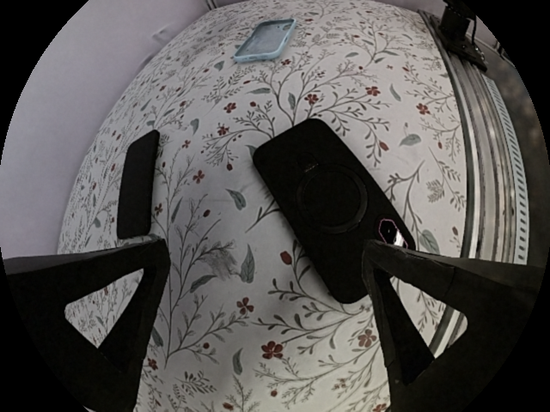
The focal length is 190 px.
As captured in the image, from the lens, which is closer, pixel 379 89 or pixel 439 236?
pixel 439 236

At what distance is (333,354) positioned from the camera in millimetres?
116

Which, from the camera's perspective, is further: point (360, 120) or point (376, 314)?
point (360, 120)

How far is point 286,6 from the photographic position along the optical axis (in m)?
0.292

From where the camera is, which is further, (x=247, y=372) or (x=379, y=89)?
(x=379, y=89)

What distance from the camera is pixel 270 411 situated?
0.107m

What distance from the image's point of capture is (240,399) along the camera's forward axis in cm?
11.6

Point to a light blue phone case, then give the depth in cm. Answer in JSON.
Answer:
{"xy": [264, 47], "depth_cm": 22.8}

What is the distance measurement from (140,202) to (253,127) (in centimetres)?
15.7

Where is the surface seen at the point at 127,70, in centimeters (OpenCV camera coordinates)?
(-43.3, -39.8, 34.1)

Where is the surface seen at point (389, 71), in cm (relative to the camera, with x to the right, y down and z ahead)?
(14.9, -17.5, 17.4)

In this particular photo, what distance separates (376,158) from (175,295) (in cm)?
23.1

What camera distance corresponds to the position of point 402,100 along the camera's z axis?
0.523 ft

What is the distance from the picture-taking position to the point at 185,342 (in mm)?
143

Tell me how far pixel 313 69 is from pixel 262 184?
0.168 metres

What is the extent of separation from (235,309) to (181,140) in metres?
0.200

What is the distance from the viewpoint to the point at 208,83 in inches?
9.18

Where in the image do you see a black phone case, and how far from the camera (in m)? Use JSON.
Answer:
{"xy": [319, 205], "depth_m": 0.139}

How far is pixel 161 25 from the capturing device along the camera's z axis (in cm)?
34.2
